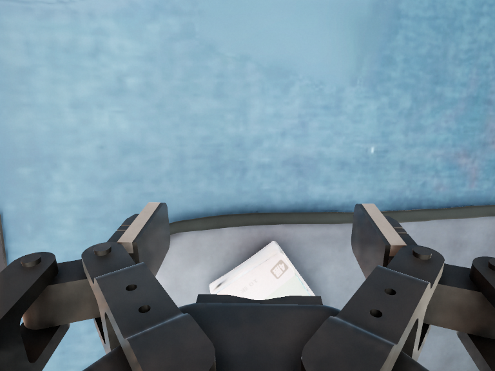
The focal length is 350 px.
Q1. how far to the surface at [141, 145] from gripper tips in each direction
A1. 0.075 m to the left, 0.015 m up and 0.074 m forward, gripper frame.

Q2. Relative to the gripper, how far over to the left or right is the surface at [486, 96]?
A2. 0.148 m to the right or so.

Q3. Align with the surface at [341, 265]: left or right?
A3. It's right for the surface at [341, 265].

Q4. How far ahead of the fingertips, along the gripper's axis, is the surface at [486, 96]?
A4. 0.103 m forward.

Q5. How far do you have to raise or lower the gripper, in its own frame, to point straight at the surface at [341, 265]?
A5. Roughly 0.068 m down.

Q6. Give the depth of the surface at [341, 265] relative to the camera.
A6. Somewhere near 0.242 m.

